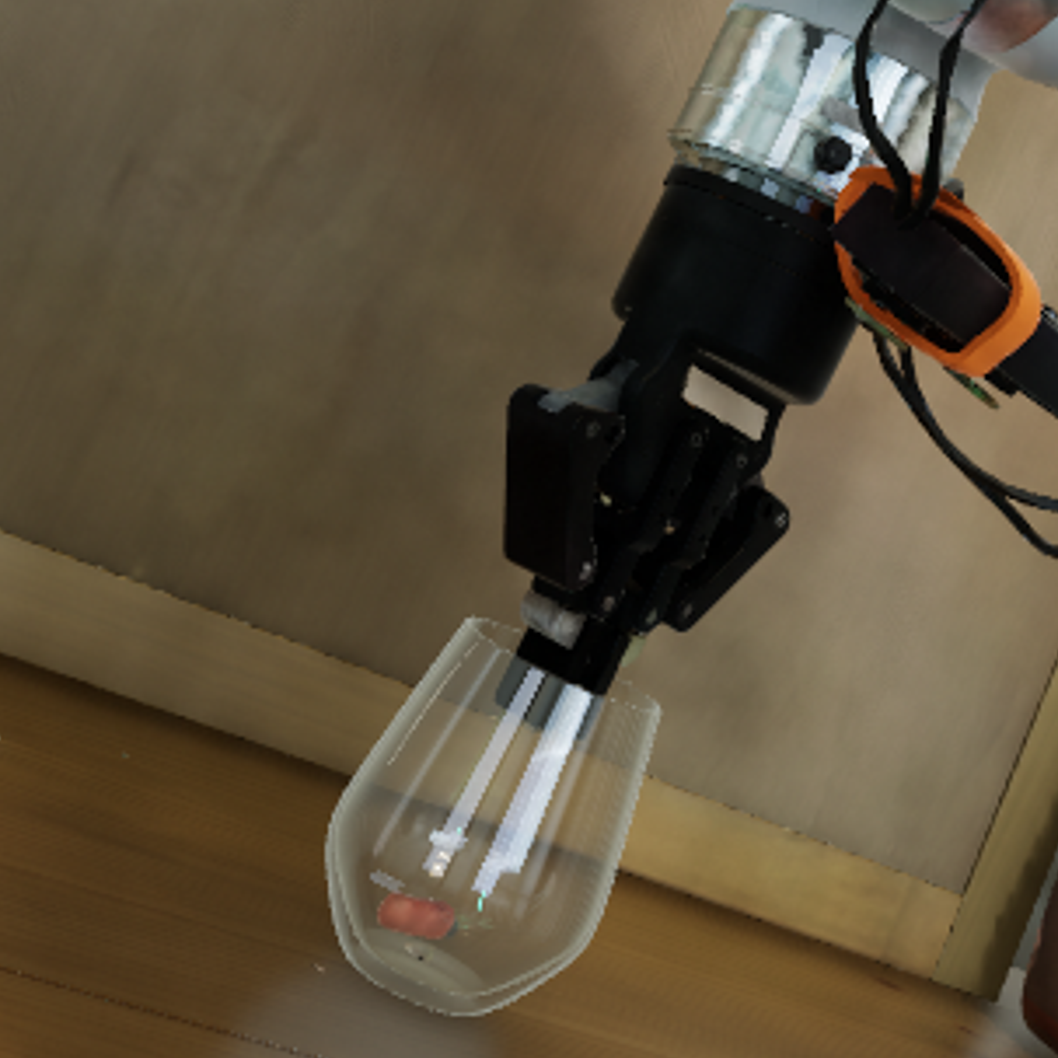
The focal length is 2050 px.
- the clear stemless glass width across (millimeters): 85
